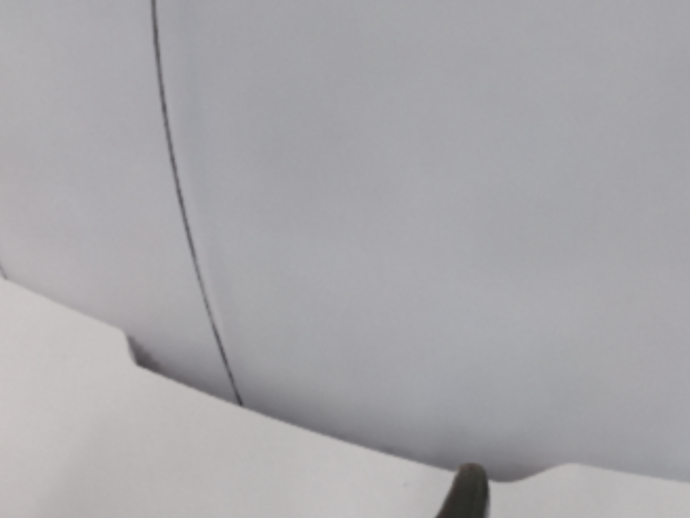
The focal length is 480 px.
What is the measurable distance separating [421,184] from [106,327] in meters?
0.38

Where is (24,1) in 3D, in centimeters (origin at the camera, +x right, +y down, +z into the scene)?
(-26.1, -19.8, 27.9)

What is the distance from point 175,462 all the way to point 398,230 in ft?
0.79

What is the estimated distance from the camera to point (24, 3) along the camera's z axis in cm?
28.0

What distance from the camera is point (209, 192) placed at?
29.9 cm

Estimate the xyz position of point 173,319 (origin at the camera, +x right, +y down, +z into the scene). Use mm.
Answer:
(-151, 48, 398)

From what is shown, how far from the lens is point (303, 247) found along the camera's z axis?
28.9 cm

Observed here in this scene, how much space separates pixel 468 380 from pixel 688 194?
0.18 meters

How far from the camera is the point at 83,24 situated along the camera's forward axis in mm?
269

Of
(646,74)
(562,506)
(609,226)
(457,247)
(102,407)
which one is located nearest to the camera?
(646,74)

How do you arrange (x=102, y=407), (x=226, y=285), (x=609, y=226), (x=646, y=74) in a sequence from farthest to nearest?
(x=102, y=407) > (x=226, y=285) > (x=609, y=226) > (x=646, y=74)

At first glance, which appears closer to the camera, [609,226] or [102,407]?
[609,226]

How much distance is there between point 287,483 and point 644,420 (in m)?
0.25

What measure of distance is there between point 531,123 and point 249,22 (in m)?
0.15

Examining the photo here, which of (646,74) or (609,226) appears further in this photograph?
(609,226)

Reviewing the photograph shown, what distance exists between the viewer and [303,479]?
30.9cm

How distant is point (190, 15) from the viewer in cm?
23.6

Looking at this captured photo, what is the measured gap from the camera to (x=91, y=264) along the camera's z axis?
0.41m

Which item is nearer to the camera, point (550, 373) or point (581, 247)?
point (581, 247)

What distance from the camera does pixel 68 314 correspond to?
18.82 inches

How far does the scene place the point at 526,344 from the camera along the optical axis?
257 mm

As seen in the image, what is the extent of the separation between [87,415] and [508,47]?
1.352ft

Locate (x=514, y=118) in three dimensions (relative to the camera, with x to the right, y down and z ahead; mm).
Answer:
(72, -63, 194)
